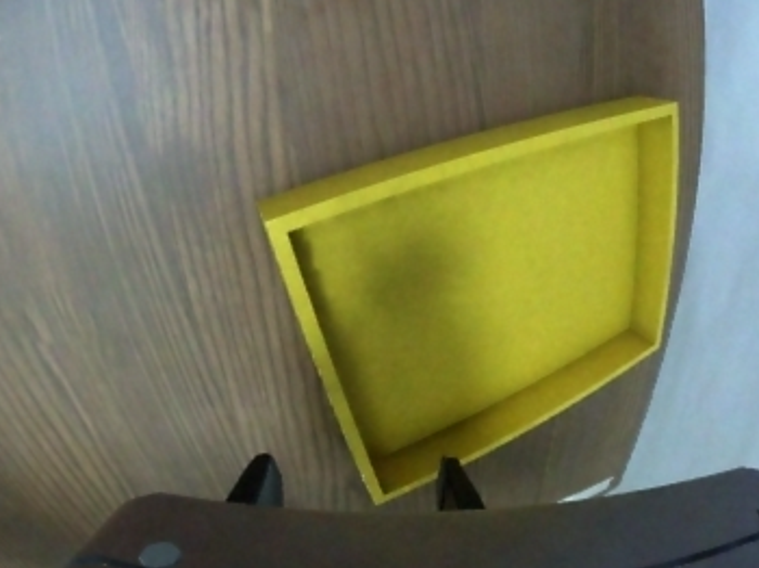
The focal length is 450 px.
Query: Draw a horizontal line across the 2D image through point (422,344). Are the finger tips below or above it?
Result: The finger tips appear below point (422,344) in the 2D image.
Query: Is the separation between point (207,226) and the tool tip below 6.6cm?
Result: no
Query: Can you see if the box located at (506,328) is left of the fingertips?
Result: no
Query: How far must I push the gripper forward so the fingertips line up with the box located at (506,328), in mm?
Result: Around 182mm forward.
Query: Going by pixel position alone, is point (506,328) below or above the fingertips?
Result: In the 2D image, point (506,328) is above the fingertips.
